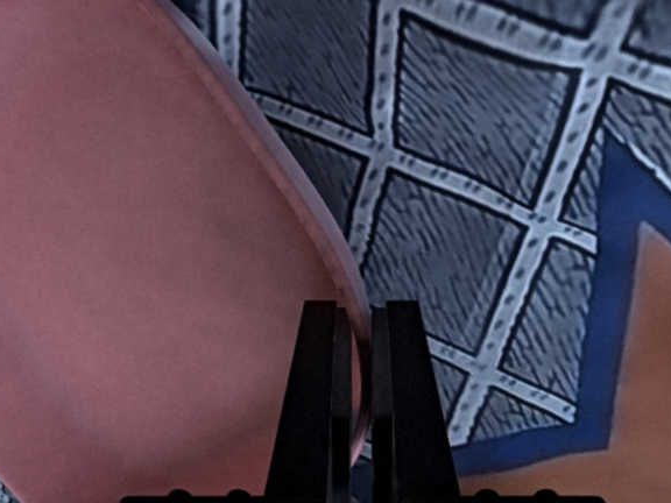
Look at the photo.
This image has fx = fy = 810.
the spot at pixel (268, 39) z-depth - 18.1 cm.
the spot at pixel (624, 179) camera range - 15.7 cm.
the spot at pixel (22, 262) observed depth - 23.5 cm.
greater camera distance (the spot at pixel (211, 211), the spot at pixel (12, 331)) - The spot at pixel (12, 331).
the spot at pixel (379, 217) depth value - 19.3 cm.
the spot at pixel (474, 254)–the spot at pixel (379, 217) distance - 2.5 cm.
